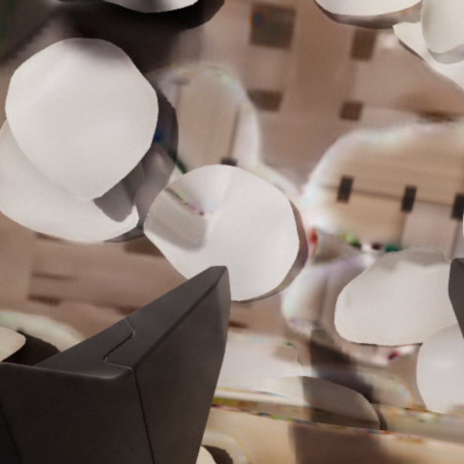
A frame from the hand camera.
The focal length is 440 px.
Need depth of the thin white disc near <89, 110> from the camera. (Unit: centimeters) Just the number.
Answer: 13
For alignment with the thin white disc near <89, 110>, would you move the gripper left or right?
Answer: left
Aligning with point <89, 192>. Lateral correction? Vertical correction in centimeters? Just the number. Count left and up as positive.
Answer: [7, 1]
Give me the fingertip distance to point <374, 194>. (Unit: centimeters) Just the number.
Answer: 4
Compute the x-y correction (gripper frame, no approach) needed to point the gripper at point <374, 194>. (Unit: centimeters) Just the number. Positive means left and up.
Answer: [-2, 1]
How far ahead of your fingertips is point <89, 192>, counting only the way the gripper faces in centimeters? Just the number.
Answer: 3
